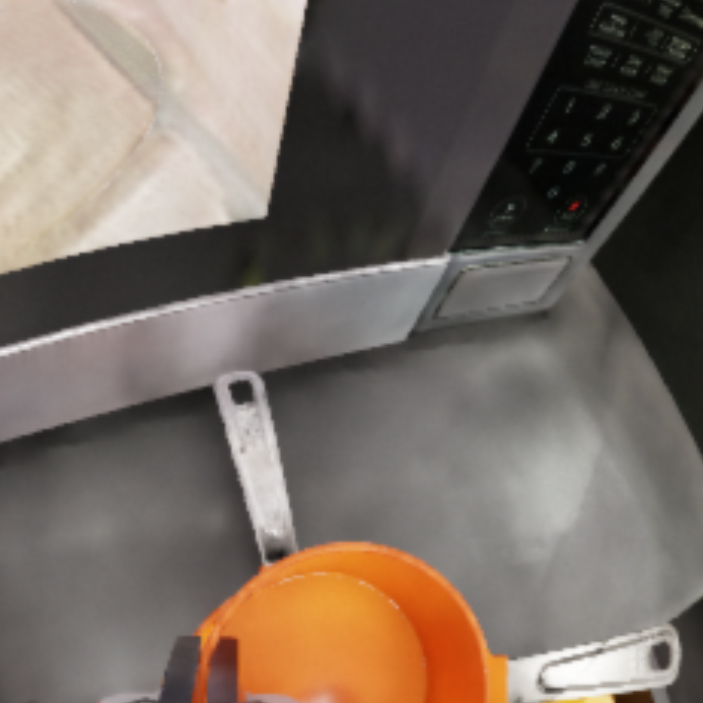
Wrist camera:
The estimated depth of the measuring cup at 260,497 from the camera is 8 in.
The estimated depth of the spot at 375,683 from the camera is 6 in.
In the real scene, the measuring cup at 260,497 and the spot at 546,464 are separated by 6 in, point to point.
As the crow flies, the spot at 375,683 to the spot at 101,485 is 5 in.
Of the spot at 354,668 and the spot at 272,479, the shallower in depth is the spot at 354,668.
